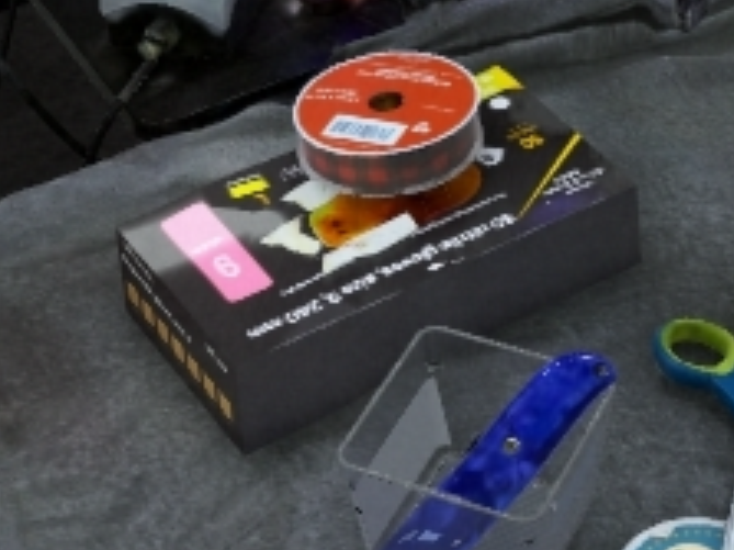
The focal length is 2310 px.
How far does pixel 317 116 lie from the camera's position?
47.81 inches

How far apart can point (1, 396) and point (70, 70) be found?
1486 mm

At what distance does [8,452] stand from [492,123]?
1.023 feet

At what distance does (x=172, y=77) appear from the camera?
4.571ft

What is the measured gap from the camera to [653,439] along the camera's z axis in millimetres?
1140

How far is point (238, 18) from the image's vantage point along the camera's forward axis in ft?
4.615

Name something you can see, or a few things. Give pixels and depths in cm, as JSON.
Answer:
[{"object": "red ribbon spool", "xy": [409, 139], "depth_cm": 118.5}]

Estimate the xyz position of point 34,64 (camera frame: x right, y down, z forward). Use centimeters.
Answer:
(-38.3, -24.3, 265.5)

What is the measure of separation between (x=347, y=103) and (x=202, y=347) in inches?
6.41

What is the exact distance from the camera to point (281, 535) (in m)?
1.108

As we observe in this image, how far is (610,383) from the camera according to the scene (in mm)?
1054

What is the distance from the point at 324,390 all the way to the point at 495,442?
0.403 ft

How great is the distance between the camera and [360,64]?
1.251 m

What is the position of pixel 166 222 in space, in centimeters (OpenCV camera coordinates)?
(-10.5, -2.7, 120.3)

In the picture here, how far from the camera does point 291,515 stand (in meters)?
1.118
